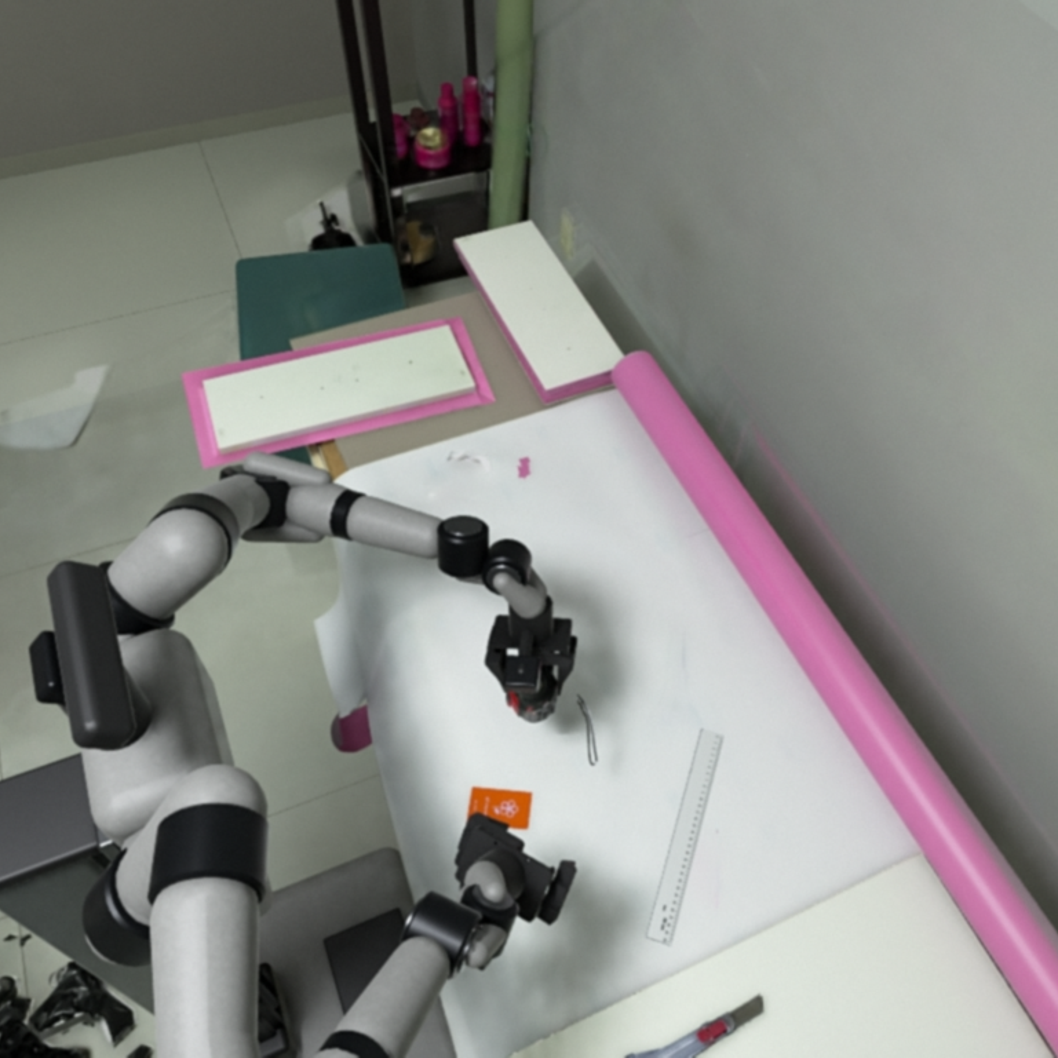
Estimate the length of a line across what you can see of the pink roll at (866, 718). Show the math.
True span ≈ 8.6 cm
Edges: (844, 734), (893, 700)
Apparent span = √((893 - 844)² + (734 - 700)²) = 60 px
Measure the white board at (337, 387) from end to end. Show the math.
True span ≈ 52.2 cm
Edges: (192, 421), (476, 355)
Apparent span = √((476 - 192)² + (421 - 355)²) = 292 px
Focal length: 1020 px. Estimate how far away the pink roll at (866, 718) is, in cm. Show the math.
Distance from the camera = focal length · true span / apparent span = 1020 · 8.6 / 60 = 146.2 cm
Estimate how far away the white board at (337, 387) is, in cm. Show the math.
Distance from the camera = focal length · true span / apparent span = 1020 · 52.2 / 292 = 182.3 cm
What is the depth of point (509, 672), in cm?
124.0
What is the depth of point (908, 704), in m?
1.97
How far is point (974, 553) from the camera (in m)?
1.63
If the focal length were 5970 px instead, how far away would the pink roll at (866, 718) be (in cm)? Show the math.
Distance from the camera = focal length · true span / apparent span = 5970 · 8.6 / 60 = 855.7 cm
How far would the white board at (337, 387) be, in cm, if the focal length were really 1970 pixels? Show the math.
Distance from the camera = focal length · true span / apparent span = 1970 · 52.2 / 292 = 352.2 cm
